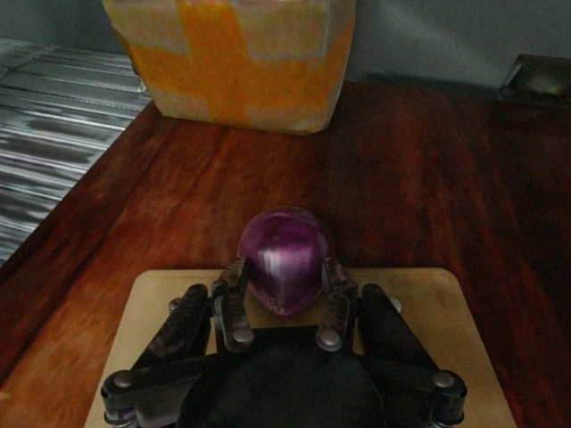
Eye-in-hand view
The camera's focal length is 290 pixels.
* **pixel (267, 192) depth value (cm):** 29
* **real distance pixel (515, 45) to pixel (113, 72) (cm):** 56
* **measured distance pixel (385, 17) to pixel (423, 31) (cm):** 5
